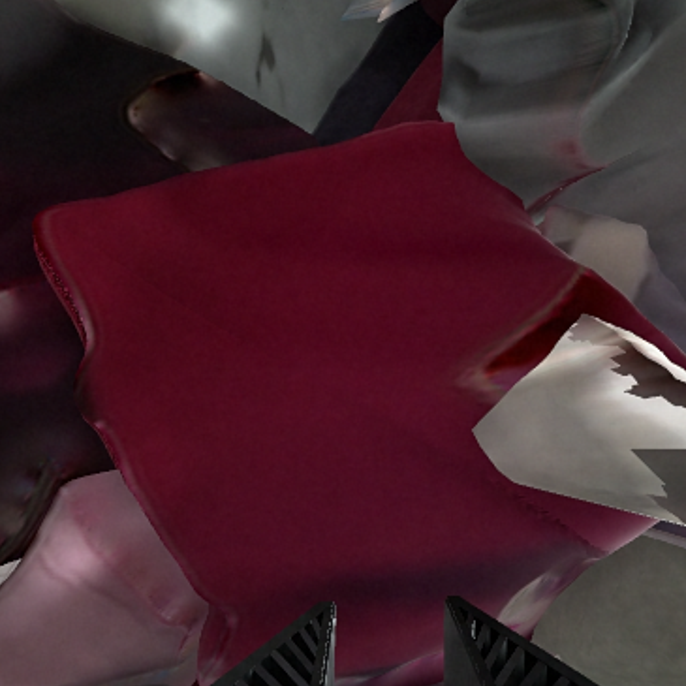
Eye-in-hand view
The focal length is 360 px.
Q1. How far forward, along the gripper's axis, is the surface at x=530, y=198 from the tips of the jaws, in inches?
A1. Approx. 1.1 in

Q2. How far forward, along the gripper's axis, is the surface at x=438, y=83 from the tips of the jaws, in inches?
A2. Approx. 2.6 in

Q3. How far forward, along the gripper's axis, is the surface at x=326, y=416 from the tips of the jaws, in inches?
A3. Approx. 0.6 in

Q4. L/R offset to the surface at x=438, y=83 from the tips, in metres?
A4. 0.025 m right

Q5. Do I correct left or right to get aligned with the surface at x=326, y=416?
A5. Left

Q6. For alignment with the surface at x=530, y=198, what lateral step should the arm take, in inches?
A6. 1.7 in right

